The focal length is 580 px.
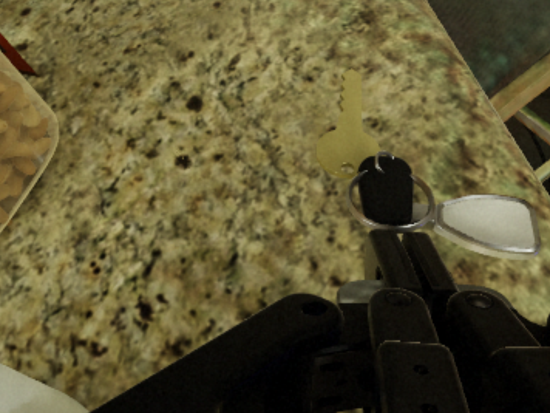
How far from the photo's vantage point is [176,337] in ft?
0.948

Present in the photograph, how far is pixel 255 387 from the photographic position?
0.102m

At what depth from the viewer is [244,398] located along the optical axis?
0.328 feet

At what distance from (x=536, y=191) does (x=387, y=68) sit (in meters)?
0.108

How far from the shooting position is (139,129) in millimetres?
355

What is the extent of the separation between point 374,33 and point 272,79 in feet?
0.225

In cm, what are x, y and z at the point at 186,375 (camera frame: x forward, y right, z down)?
(9.7, -1.5, 2.8)

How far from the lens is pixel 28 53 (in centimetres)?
40.7

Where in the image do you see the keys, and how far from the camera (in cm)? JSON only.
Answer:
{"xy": [475, 221], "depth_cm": 18.2}

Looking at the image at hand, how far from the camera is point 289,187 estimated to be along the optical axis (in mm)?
315

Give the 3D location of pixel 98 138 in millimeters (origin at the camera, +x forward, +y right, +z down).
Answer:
(358, -110, -42)

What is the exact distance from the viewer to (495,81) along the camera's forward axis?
28.88 inches

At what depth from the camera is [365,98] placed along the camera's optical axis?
33.3 cm

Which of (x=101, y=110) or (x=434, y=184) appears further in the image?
(x=101, y=110)

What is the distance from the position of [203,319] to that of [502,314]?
194 mm

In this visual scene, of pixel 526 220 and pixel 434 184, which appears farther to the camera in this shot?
pixel 434 184

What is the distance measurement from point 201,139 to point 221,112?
2.2 centimetres

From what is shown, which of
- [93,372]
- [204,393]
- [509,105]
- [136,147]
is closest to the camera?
[204,393]
